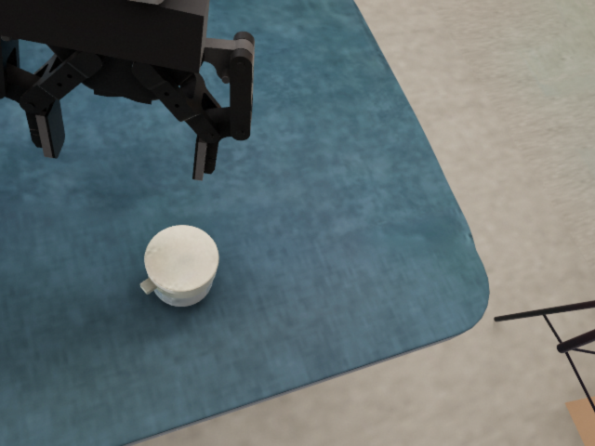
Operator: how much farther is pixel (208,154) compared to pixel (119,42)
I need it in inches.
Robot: 5.6
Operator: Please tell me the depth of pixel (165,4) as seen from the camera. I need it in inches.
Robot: 7.4
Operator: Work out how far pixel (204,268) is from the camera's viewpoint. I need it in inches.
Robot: 15.7
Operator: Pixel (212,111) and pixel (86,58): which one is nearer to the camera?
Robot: pixel (86,58)
